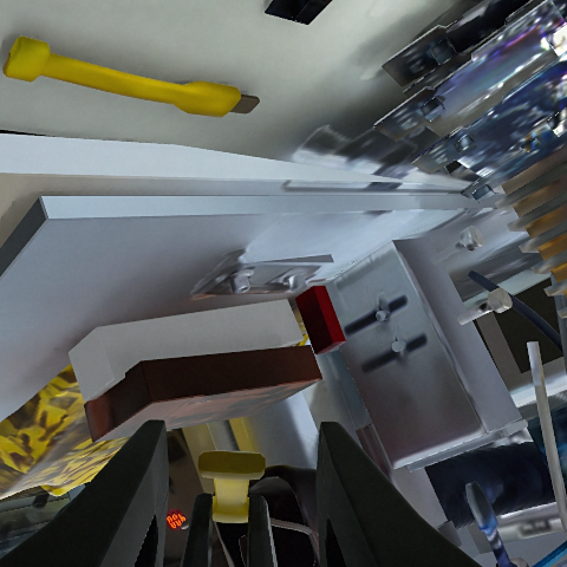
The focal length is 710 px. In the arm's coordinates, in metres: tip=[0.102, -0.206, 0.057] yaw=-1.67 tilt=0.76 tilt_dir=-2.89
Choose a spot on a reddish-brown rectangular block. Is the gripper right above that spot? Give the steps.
Reddish-brown rectangular block: pixel (158, 396)
Where the gripper would land: (108, 8)
Offset right in the picture ≈ -0.018 m (measured in the arm's xy plane; from this camera angle, the point appears right of the landing spot)
Offset up in the picture ≈ -0.128 m
Picture right, in the arm's axes = (cos(yaw), sin(yaw)) = (cos(-1.67), sin(-1.67)) = (-0.099, -0.995)
Picture up, in the arm's axes = (-sin(yaw), cos(yaw)) = (0.995, -0.099)
Move = offset right · picture right + offset up · picture up = -0.018 · (-0.099, -0.995) + (-0.128) · (0.995, -0.099) = (-0.126, 0.031) m
Goal = tip + move = (0.102, -0.206) + (-0.126, 0.031) = (-0.024, -0.175) m
Length of the move = √((-0.126)² + 0.031²) = 0.130 m
Lined up (within 0.02 m)? 0.130 ≥ 0.02, so no
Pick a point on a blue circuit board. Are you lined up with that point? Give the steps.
Blue circuit board: pixel (556, 112)
Where the gripper would land: (108, 8)
Offset right in the picture ≈ 0.121 m
Offset up in the picture ≈ -0.063 m
Picture right, in the arm's axes = (cos(yaw), sin(yaw)) = (cos(-1.67), sin(-1.67)) = (-0.099, -0.995)
Picture up, in the arm's axes = (-sin(yaw), cos(yaw)) = (0.995, -0.099)
Move = offset right · picture right + offset up · picture up = 0.121 · (-0.099, -0.995) + (-0.063) · (0.995, -0.099) = (-0.075, -0.114) m
Goal = tip + move = (0.102, -0.206) + (-0.075, -0.114) = (0.027, -0.320) m
Length of the move = √((-0.075)² + (-0.114)²) = 0.136 m
Lined up (within 0.02 m)? 0.136 ≥ 0.02, so no
